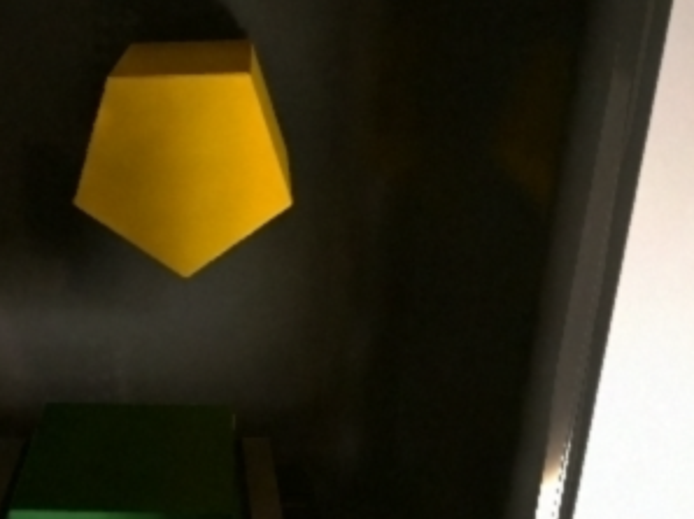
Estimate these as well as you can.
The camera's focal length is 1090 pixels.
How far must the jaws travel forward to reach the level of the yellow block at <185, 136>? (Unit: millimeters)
Still 18 mm.
